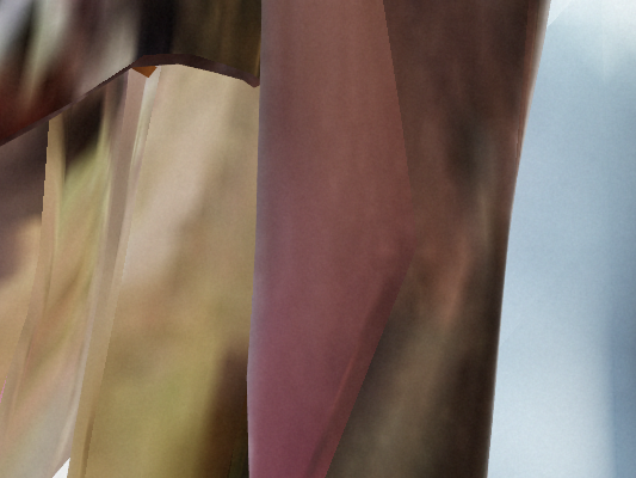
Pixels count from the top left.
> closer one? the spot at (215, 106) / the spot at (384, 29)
The spot at (384, 29).
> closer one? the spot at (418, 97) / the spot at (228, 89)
The spot at (418, 97).
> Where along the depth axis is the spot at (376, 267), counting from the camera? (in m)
0.078 m.
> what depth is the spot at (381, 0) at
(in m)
0.073 m.
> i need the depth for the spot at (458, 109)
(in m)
0.073 m.
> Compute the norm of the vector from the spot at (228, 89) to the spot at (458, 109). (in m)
0.078 m.
